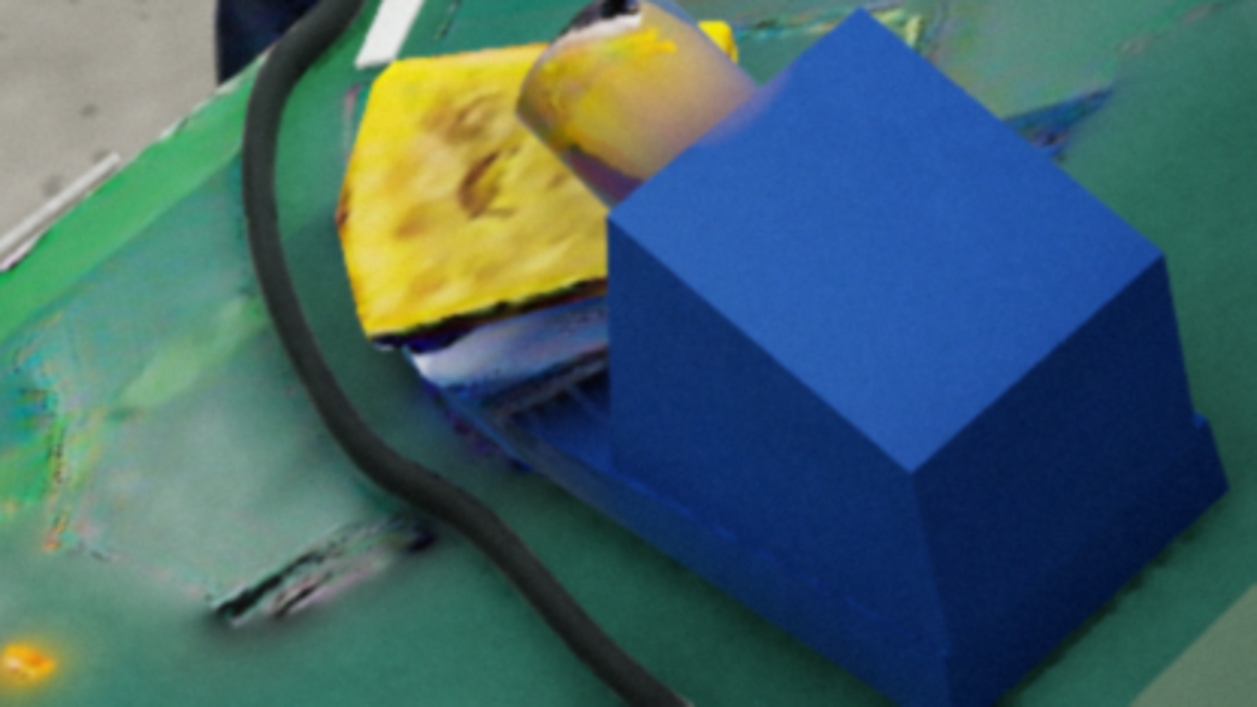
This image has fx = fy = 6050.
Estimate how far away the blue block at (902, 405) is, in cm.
92.5
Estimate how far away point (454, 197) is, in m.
1.00
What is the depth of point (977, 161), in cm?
90.7
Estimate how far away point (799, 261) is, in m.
0.90
